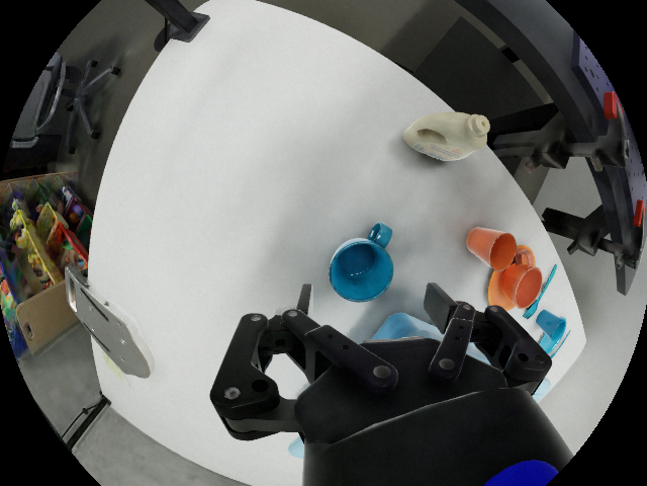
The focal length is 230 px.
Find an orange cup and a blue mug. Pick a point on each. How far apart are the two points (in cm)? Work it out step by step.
Orange cup: at (527, 290), depth ≈ 22.1 cm
Blue mug: at (357, 279), depth ≈ 23.5 cm
Difference across the image ≈ 25.0 cm
Depth difference = 23.5 - 22.1 = 1.4 cm
Total distance = √(difference across the image² + depth difference²) = √(25.0² + 1.4²) = 25.0 cm
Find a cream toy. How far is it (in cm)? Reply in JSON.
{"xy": [457, 144], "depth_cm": 14.5}
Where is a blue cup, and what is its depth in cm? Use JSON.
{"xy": [549, 323], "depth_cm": 22.6}
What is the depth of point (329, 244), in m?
0.235
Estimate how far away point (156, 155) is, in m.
0.211
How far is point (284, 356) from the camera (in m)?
0.277
